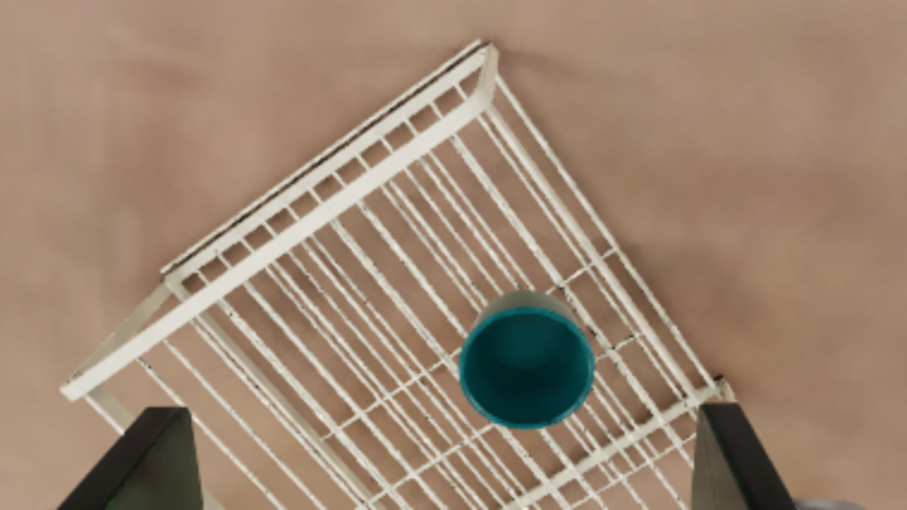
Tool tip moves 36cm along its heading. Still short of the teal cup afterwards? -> Nope.
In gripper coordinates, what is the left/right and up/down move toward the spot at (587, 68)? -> Right by 6.0cm, up by 2.6cm.
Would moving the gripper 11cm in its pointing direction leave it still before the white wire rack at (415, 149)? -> Yep.
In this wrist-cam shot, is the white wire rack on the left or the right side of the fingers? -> Left.
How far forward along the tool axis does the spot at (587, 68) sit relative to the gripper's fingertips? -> Approx. 43.0cm.
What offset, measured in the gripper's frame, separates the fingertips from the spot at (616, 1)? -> Right by 7.7cm, up by 6.7cm, forward by 42.7cm.
